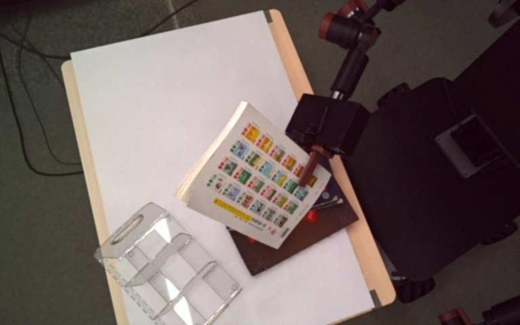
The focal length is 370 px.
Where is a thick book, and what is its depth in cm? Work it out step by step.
Location: (242, 170)
Edges: (223, 224), (289, 137)
Apparent size = √((289 - 223)² + (224 - 137)²) = 109 px
True size ≈ 18.5 cm
Distance = focal length · true size / apparent size = 370 · 18.5 / 109 = 62.8 cm
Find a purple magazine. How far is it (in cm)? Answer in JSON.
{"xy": [340, 200], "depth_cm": 83.1}
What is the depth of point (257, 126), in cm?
59.1
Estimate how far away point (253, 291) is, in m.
0.787
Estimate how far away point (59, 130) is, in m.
1.594
